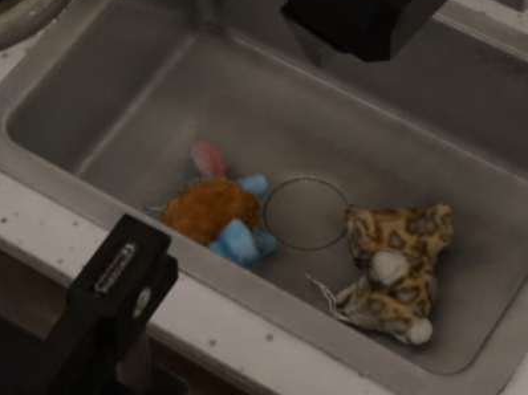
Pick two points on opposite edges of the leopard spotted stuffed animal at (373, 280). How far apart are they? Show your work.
Physical span ≈ 5.6 cm
Endpoints: (363, 328), (389, 208)
Apparent span = √((389 - 363)² + (328 - 208)²) = 123 px
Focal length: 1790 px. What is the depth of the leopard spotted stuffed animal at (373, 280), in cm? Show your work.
Distance = focal length × physical span / apparent span = 1790 × 5.6 / 123 = 81.5 cm
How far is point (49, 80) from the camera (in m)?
0.792
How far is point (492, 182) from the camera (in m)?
0.830
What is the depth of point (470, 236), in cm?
81.3
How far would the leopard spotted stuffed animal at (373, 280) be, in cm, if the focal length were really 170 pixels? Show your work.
Distance = focal length × physical span / apparent span = 170 × 5.6 / 123 = 7.7 cm
